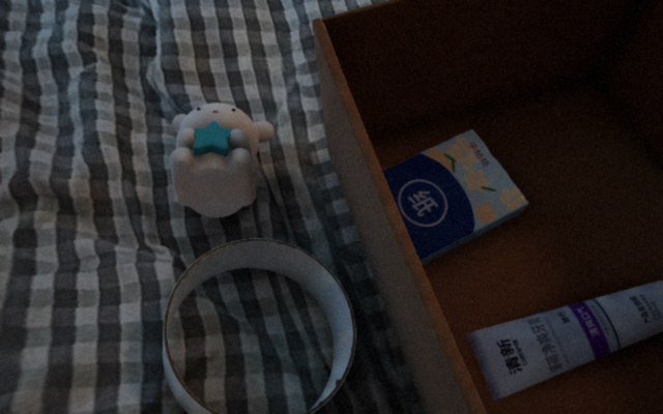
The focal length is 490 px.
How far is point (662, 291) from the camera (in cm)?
24.6
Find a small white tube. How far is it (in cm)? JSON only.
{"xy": [547, 345], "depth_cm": 24.9}
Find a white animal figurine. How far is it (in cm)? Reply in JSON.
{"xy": [199, 160], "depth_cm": 24.3}
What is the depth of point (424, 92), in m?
0.28
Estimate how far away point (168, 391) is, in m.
0.22
